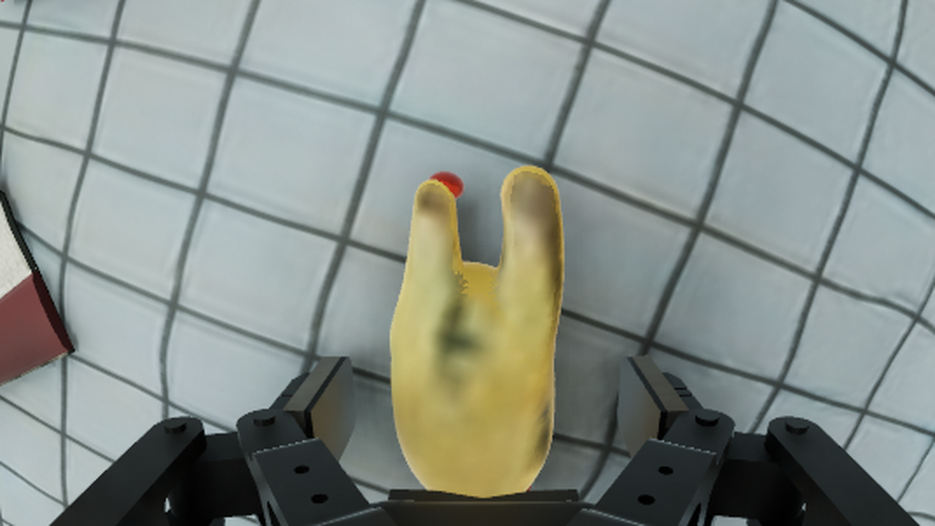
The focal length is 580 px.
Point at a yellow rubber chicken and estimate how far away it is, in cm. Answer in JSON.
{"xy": [504, 374], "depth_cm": 12.7}
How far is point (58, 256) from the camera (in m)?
0.157
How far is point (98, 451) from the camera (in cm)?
17.9
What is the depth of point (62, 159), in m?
0.153
